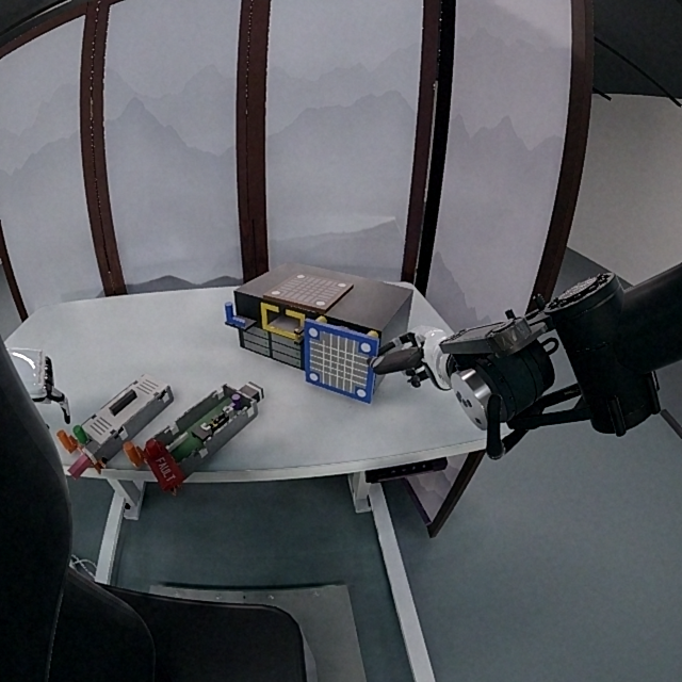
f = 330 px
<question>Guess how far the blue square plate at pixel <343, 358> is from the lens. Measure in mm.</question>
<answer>490</answer>
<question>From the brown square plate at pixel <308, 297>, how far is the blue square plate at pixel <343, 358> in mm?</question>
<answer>120</answer>
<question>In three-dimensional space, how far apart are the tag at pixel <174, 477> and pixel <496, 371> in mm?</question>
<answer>355</answer>
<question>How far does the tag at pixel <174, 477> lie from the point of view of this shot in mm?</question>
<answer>335</answer>
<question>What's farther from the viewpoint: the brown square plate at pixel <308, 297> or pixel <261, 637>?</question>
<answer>brown square plate at pixel <308, 297></answer>
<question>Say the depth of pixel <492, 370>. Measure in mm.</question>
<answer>222</answer>
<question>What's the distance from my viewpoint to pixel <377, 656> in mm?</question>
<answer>711</answer>
